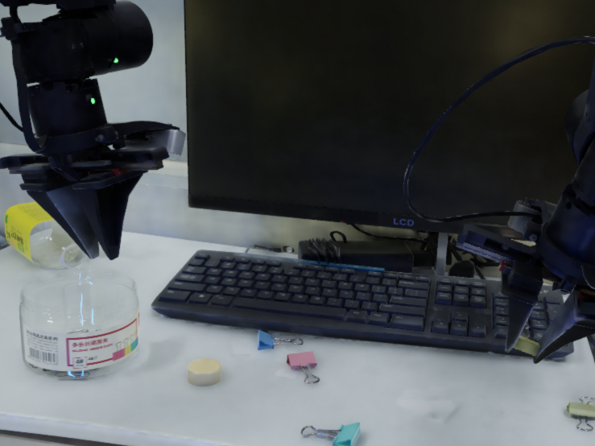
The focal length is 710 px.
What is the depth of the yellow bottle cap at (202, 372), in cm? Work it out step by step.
Physical size ≈ 3.0 cm
Edge pixels: (186, 372), (221, 372)
Apparent size = 221 - 186 = 35 px
Distance from the camera = focal length * physical size / apparent size = 710 * 3.0 / 35 = 60.9 cm
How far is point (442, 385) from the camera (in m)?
0.668
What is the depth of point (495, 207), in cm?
82.4
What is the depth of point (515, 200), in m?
0.819
